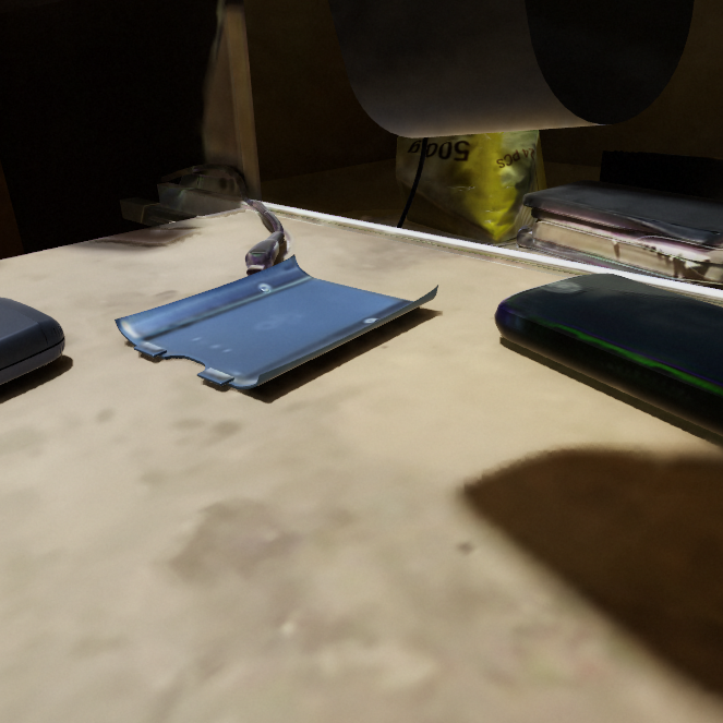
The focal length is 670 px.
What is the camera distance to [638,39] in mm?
75

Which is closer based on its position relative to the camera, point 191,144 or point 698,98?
point 191,144

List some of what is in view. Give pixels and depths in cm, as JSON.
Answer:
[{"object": "blue phone back cover", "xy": [242, 356], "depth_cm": 16.9}, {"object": "black cable", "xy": [266, 250], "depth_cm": 23.2}, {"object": "small black smartphone", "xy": [634, 342], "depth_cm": 14.4}]

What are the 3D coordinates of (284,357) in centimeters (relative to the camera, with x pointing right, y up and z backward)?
(-1.9, 0.1, -16.7)

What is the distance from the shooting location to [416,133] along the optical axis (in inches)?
3.97

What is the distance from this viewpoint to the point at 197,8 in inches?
13.48

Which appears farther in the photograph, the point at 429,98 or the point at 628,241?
the point at 628,241

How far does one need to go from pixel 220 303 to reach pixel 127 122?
292 millimetres

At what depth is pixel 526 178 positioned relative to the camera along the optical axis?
572mm

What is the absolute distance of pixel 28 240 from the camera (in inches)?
25.76

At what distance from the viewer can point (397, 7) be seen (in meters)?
0.083

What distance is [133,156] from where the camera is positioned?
0.443m

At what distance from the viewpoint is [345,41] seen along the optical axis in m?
0.095

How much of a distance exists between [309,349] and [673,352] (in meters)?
0.084

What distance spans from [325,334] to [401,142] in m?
0.460

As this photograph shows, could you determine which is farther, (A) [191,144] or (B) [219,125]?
(A) [191,144]

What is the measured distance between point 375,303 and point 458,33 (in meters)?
0.126

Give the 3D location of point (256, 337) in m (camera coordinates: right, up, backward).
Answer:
(-0.028, 0.006, -0.180)
